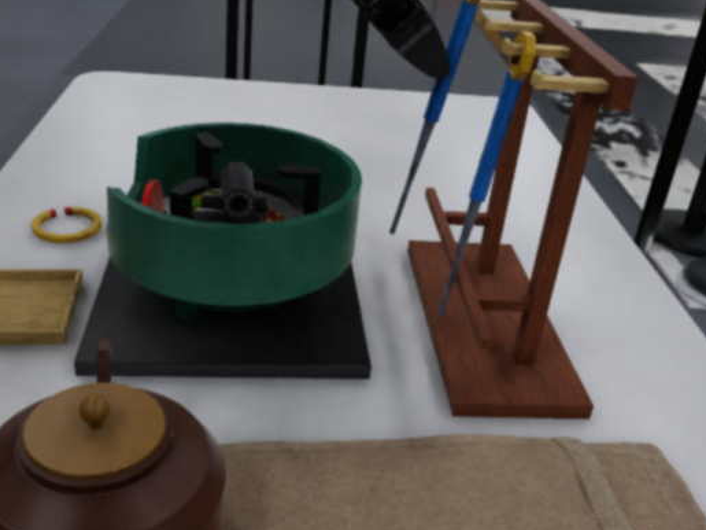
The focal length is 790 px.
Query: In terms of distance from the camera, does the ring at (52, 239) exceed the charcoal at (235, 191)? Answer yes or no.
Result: Yes
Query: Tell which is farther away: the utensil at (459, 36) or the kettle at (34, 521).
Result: The utensil is deeper.
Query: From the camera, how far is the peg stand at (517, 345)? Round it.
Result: Maybe 53 centimetres.
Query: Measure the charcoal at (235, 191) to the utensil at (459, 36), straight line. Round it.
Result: Around 18 centimetres.
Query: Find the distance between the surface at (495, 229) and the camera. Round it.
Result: 61 centimetres, roughly.
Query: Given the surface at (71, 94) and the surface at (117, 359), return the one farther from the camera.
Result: The surface at (71, 94) sits farther back.
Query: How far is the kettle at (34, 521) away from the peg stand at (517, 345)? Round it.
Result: Around 33 centimetres.
